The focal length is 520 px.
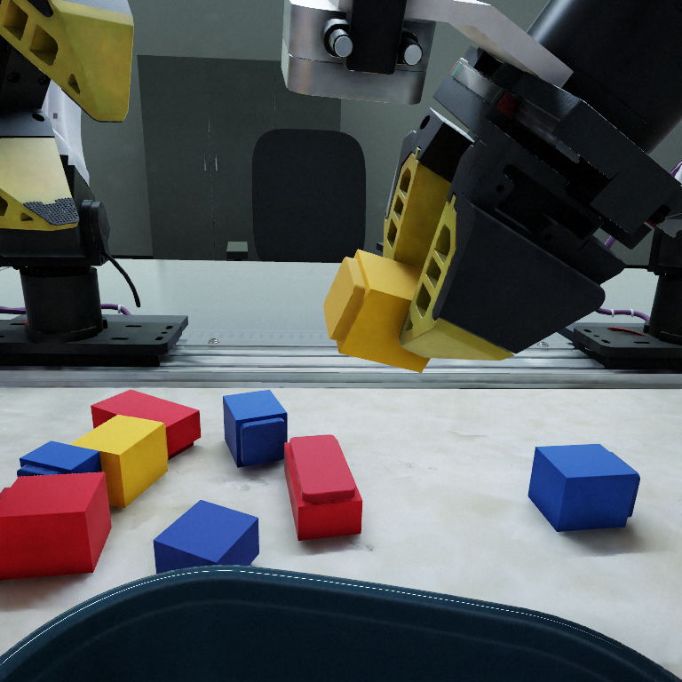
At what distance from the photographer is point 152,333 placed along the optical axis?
1.646 ft

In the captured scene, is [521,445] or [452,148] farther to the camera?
[521,445]

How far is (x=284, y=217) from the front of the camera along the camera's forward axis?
2100mm

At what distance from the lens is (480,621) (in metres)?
0.131

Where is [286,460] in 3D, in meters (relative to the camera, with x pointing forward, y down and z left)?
(0.300, 0.068, 0.031)

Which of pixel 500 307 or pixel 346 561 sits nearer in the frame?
pixel 500 307

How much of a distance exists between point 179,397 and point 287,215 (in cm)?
177.7

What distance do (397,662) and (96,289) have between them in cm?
44.7

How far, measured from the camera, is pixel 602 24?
146 mm

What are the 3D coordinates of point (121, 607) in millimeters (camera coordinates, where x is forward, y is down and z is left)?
(133, 67, 56)

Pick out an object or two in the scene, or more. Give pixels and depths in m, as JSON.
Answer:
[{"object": "blue toy brick", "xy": [597, 497], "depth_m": 0.264}, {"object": "red toy brick", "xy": [306, 472], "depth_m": 0.269}, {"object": "yellow toy brick", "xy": [382, 305], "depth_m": 0.198}]

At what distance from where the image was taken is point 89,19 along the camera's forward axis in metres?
0.190

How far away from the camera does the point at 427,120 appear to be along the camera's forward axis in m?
0.209

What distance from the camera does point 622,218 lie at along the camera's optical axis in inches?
5.81

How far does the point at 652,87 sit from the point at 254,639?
0.622 feet

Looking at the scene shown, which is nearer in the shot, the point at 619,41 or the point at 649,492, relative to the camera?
the point at 619,41

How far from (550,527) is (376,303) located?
0.533ft

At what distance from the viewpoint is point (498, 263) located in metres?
0.160
